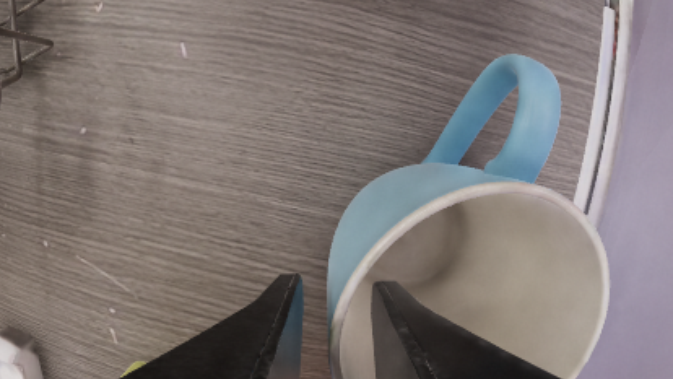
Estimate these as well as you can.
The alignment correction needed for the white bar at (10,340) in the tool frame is 0.207 meters to the left and 0.066 meters down.
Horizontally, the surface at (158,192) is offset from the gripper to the left.
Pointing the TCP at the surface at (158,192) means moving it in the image up.
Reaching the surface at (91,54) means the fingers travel 0.127 meters to the left, 0.104 meters up and 0.067 meters forward.
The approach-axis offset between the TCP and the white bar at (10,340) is 0.068 meters.
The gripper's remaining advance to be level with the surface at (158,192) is 0.076 meters.
